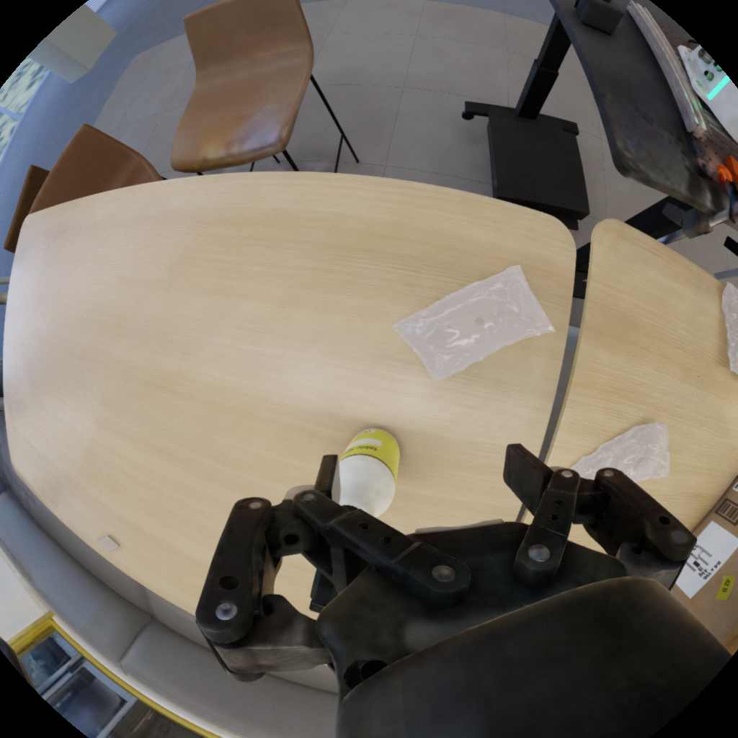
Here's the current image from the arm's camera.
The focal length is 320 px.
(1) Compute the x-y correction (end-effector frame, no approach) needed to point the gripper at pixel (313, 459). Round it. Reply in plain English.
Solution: Needs 4 inches left and 5 inches down to point at pixel (313, 459).
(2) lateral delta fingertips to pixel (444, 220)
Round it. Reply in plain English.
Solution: My estimate is 3 inches right.
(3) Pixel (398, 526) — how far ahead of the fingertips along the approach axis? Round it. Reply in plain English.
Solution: Close to 9 inches.
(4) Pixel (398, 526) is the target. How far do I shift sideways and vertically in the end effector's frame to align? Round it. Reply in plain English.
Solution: Aligning the claw with pixel (398, 526) in the gripper's own frame takes 1 inch right and 9 inches down.
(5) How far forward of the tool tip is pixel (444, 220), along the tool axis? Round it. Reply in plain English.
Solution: It's 10 inches.
